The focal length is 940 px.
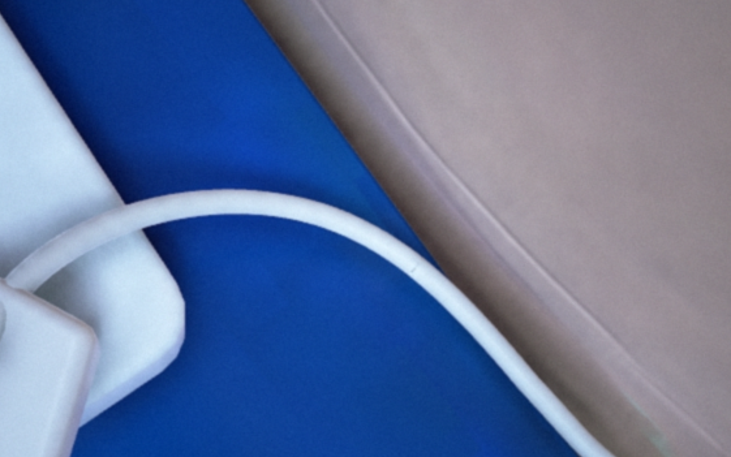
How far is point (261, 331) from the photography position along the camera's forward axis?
0.228 m

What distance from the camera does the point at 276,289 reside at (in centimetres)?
23.2

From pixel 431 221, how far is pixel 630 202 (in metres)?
0.110

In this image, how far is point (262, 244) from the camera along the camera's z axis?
0.234 metres

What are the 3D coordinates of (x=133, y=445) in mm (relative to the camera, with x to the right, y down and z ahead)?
(-53, 50, 215)

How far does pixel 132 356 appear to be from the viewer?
196 millimetres

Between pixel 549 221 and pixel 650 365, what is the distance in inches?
1.73

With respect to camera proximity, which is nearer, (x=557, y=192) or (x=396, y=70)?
(x=557, y=192)

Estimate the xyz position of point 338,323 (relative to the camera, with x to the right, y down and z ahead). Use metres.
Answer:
(-0.007, 0.023, 0.232)

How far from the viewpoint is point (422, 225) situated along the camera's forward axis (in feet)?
0.909

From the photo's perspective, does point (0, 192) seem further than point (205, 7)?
No

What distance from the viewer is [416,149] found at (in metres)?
0.226

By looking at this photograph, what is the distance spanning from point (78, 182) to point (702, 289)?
12.9cm

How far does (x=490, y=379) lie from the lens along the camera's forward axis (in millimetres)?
235

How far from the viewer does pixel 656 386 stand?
212 millimetres

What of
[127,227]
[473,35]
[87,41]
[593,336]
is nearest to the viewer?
[473,35]

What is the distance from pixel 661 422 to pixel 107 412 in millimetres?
133

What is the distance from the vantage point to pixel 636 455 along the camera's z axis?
261mm

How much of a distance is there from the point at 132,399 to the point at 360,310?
2.29 inches

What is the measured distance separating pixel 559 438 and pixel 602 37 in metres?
0.122

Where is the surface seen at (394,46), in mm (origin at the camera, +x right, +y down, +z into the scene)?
(6, -37, 192)

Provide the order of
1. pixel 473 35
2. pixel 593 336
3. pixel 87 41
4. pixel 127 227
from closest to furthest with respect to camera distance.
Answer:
pixel 473 35 → pixel 127 227 → pixel 593 336 → pixel 87 41

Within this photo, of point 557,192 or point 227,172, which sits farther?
point 227,172
